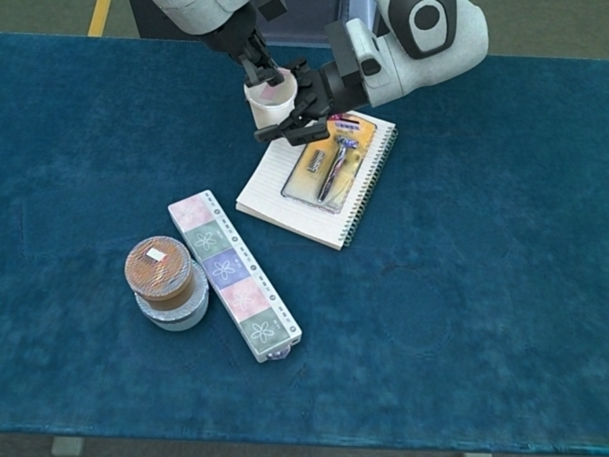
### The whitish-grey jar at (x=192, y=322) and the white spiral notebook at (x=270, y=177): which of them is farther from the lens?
the white spiral notebook

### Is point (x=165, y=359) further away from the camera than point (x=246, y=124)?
no

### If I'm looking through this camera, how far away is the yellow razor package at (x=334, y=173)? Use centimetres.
96.0 centimeters

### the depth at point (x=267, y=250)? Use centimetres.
93.0 centimeters

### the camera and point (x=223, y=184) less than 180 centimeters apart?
yes

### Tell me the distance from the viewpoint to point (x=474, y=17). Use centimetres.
79.7 centimeters

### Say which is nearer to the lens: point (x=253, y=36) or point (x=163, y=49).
point (x=253, y=36)

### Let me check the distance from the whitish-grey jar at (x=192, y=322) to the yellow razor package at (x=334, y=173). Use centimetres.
31.7 centimeters

